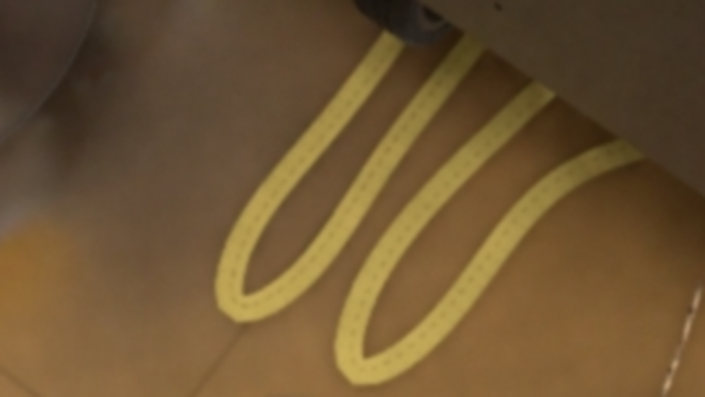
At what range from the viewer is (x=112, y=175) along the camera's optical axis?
0.765 meters

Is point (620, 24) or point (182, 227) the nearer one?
point (620, 24)

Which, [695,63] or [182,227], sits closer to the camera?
[695,63]

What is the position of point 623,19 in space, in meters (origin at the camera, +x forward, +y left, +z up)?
(0.408, -0.104, 0.069)

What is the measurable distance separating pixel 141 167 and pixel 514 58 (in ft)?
1.083

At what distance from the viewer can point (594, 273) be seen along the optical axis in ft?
2.317

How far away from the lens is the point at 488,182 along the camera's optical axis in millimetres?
731

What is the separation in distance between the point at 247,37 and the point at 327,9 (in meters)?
0.059

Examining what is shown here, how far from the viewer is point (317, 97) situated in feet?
2.500

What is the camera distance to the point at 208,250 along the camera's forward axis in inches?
29.28

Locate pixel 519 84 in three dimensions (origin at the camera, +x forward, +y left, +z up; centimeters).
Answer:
(74.6, -11.7, 8.0)

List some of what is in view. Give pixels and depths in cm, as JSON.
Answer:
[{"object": "yellow tape measure", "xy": [356, 328], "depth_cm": 71.5}]

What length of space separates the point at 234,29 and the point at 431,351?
0.872 ft

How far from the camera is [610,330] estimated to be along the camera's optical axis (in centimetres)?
69.5

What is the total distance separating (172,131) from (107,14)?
0.322 ft

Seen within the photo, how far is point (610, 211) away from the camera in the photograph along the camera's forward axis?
0.716 m

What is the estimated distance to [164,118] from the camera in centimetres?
77.1
